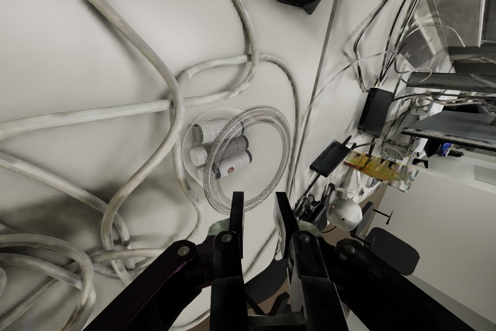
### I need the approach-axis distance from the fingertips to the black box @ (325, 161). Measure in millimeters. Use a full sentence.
The along-axis distance from the fingertips to the black box @ (325, 161) works out to 302 mm.

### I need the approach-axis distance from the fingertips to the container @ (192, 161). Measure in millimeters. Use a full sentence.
The along-axis distance from the fingertips to the container @ (192, 161) works out to 76 mm.

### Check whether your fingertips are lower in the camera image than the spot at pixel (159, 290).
No.

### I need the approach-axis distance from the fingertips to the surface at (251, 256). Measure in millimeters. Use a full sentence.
The along-axis distance from the fingertips to the surface at (251, 256) works out to 182 mm.

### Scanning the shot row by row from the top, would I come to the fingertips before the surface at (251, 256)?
Yes.

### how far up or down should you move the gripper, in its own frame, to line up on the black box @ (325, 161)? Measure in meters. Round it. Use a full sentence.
The up/down move of the end effector in its own frame that lines it up with the black box @ (325, 161) is 0.11 m down.

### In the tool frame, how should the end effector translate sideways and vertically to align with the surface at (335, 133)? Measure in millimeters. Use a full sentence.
To center the surface at (335, 133) on the tool axis, the gripper moves 225 mm right and 58 mm down.

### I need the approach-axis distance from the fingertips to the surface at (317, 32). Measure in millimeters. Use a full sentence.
The along-axis distance from the fingertips to the surface at (317, 32) works out to 267 mm.

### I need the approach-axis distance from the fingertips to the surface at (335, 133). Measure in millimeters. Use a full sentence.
The along-axis distance from the fingertips to the surface at (335, 133) works out to 363 mm.

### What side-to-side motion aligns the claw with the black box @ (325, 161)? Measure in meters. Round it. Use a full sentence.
The lateral offset of the black box @ (325, 161) from the gripper fingertips is 0.19 m right.

